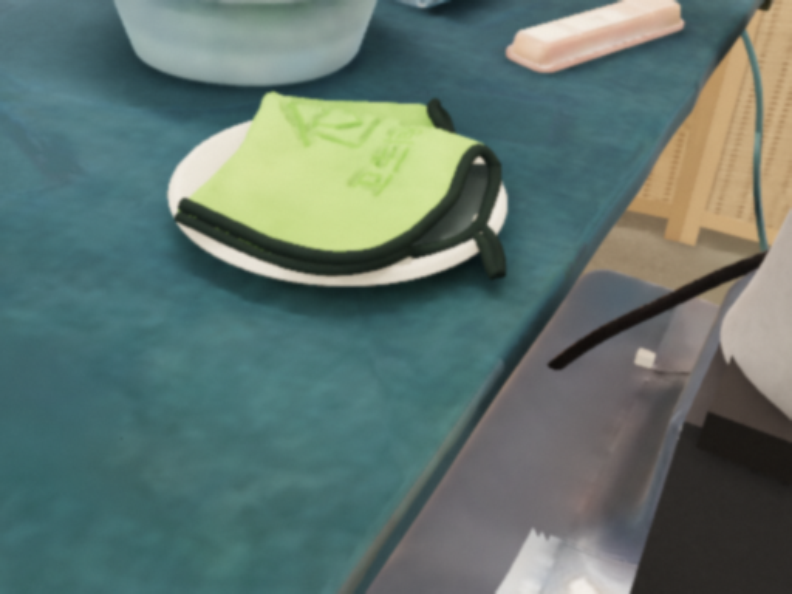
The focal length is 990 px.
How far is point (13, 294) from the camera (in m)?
0.527
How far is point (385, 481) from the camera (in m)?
0.434
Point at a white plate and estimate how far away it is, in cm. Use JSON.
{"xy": [409, 273], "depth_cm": 53.3}
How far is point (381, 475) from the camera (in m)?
0.437
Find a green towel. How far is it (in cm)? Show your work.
Pixel: (308, 198)
Edge pixels: (209, 180), (499, 191)
Apparent size = sqrt((499 - 209)^2 + (191 - 180)^2) = 290 px
True size: about 17.5 cm
Depth = focal length * true size / apparent size = 990 * 17.5 / 290 = 59.7 cm
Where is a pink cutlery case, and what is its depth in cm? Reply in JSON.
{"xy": [563, 44], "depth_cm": 81.4}
